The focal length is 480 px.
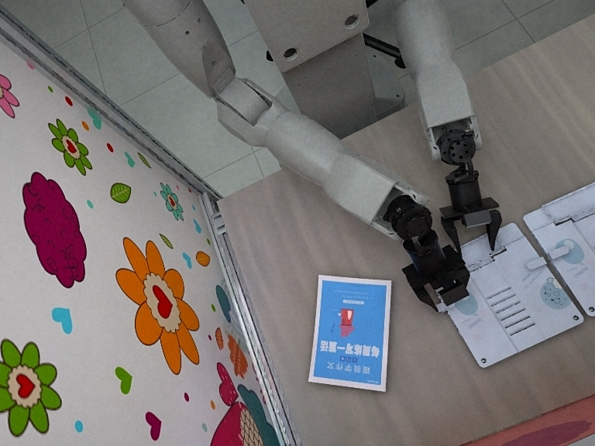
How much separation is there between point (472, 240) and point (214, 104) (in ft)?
5.115

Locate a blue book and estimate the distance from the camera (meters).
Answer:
(350, 344), 1.003 meters

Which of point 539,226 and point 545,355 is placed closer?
point 545,355

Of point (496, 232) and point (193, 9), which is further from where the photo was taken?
point (496, 232)

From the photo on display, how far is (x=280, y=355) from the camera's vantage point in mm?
1052

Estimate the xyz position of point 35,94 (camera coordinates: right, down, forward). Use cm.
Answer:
(-39.9, -19.5, 71.4)

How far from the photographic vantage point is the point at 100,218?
28.98 inches

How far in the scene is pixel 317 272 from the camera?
1086 millimetres

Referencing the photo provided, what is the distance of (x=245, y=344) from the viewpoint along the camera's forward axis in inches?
43.94

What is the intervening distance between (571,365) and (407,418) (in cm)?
31.9

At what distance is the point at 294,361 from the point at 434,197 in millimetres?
471

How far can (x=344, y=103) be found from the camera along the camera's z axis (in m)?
1.170

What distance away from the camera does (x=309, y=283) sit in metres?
1.084

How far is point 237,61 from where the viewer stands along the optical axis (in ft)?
7.473

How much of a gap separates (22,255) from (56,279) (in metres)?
0.054

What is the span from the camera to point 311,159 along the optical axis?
896mm

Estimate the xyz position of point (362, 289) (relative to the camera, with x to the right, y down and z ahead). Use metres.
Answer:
(0.138, 0.142, 1.031)

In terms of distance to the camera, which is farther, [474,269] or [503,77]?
[503,77]
